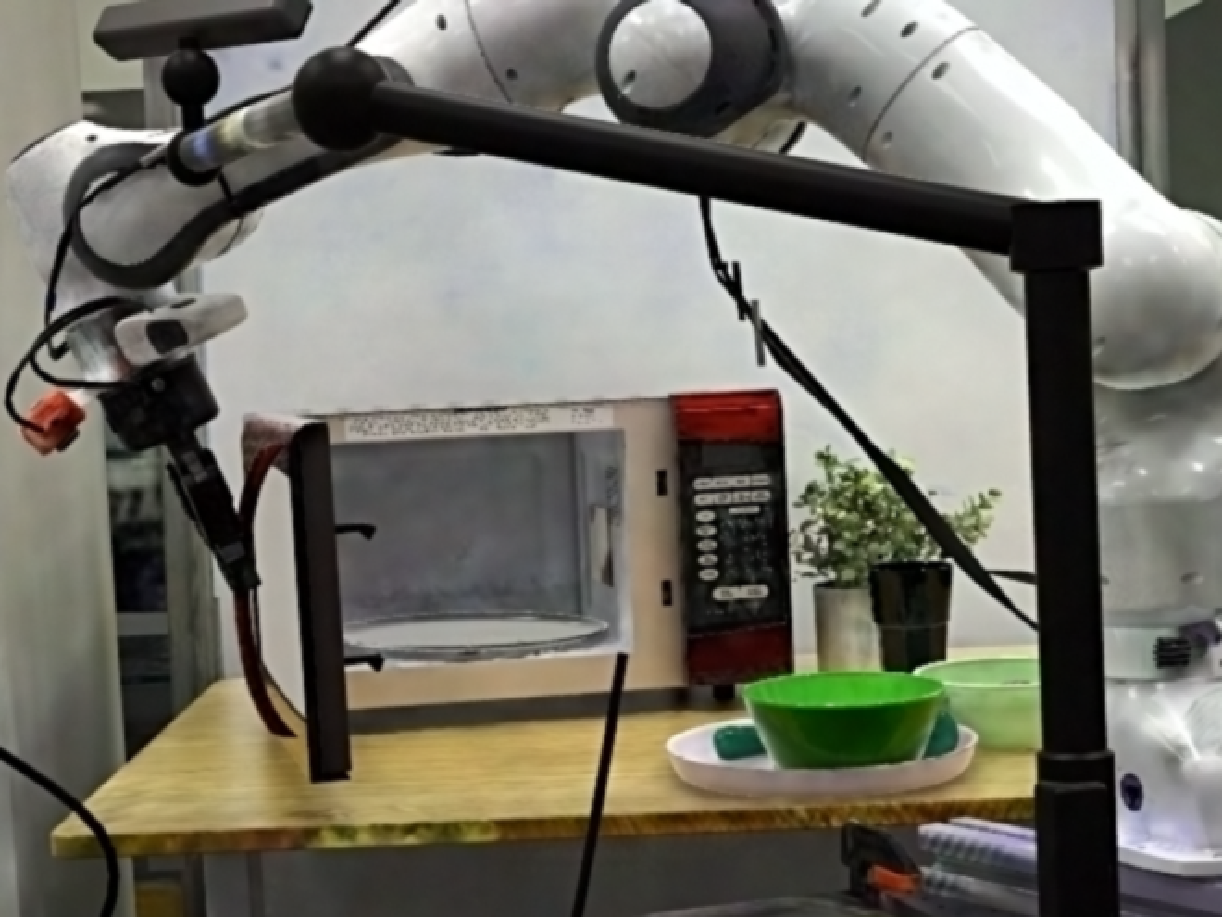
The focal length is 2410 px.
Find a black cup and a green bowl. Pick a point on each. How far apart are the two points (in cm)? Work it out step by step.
Black cup: pixel (922, 599), depth ≈ 213.4 cm
Green bowl: pixel (880, 710), depth ≈ 178.8 cm
Difference in the image plane ≈ 11.1 cm
Depth difference = 213.4 − 178.8 = 34.6 cm
Straight-line distance = √(difference in the image plane² + depth difference²) = √(11.1² + 34.6²) = 36.3 cm
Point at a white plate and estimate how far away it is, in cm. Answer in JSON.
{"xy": [685, 749], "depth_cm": 196.8}
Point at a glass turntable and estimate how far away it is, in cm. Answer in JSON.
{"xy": [448, 636], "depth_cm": 233.8}
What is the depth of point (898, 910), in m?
1.57
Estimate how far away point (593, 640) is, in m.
2.38
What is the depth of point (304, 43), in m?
2.57
